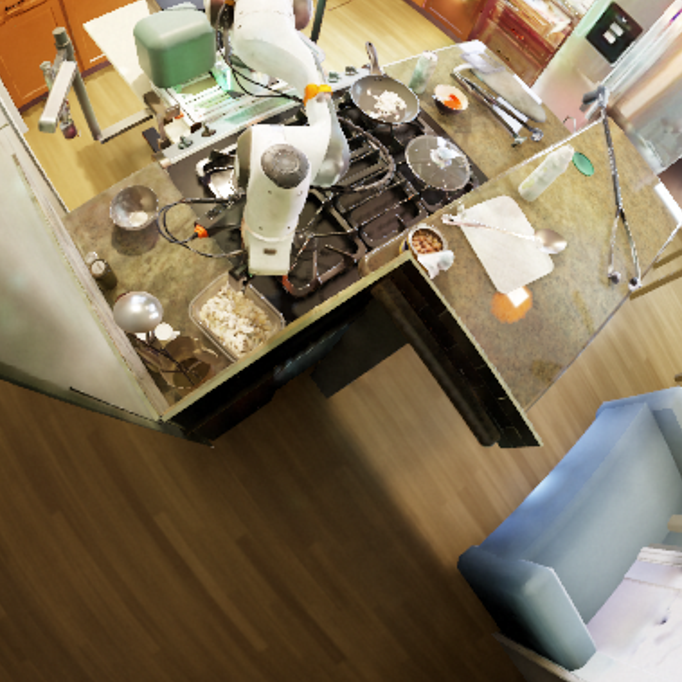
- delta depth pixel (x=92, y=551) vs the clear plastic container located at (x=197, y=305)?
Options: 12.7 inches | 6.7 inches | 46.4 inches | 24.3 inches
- 24.3 inches
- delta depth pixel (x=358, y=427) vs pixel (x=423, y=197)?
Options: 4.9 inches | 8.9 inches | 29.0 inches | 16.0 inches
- 29.0 inches
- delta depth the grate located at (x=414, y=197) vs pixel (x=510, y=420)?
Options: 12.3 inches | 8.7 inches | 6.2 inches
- 12.3 inches
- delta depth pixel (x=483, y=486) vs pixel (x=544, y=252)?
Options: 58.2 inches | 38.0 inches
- 38.0 inches
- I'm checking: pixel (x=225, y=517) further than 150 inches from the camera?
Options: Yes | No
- No
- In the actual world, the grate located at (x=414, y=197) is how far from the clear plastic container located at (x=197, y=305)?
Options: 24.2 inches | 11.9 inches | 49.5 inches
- 24.2 inches
